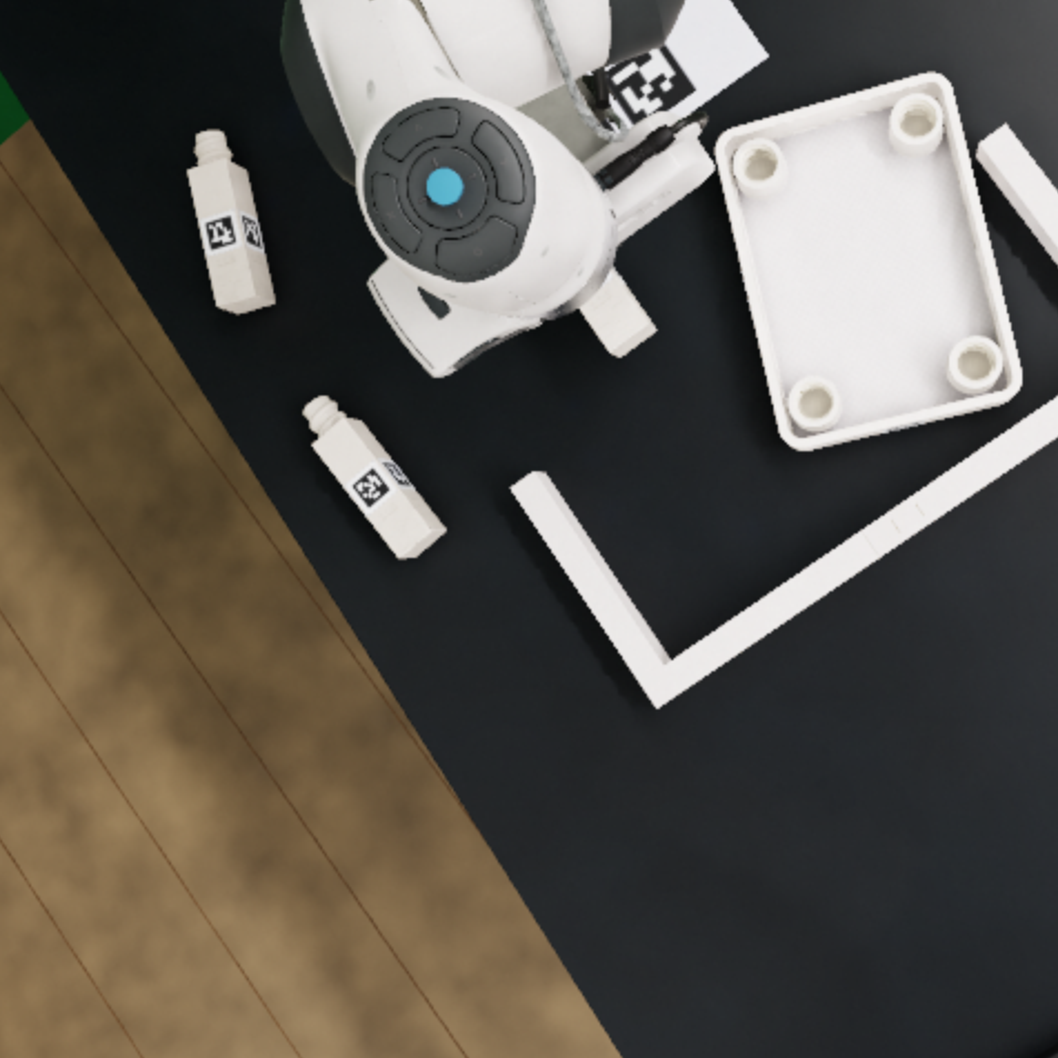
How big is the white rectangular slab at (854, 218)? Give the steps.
True size ≈ 21.2 cm
Edge pixels: (826, 101), (906, 426)
Apparent size = √((906 - 826)² + (426 - 101)²) = 335 px
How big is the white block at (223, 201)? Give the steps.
True size ≈ 12.8 cm
Edge pixels: (208, 131), (247, 310)
Apparent size = √((247 - 208)² + (310 - 131)²) = 183 px
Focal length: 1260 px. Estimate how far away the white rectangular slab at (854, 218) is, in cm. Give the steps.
Distance from the camera = focal length × true size / apparent size = 1260 × 21.2 / 335 = 79.7 cm
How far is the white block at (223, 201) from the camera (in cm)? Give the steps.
Distance from the camera = focal length × true size / apparent size = 1260 × 12.8 / 183 = 88.1 cm
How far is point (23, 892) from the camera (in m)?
1.735
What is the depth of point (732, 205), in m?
0.803
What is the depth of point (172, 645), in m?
1.704
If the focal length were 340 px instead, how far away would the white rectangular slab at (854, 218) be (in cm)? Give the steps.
Distance from the camera = focal length × true size / apparent size = 340 × 21.2 / 335 = 21.5 cm
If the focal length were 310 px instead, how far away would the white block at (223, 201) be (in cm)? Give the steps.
Distance from the camera = focal length × true size / apparent size = 310 × 12.8 / 183 = 21.7 cm
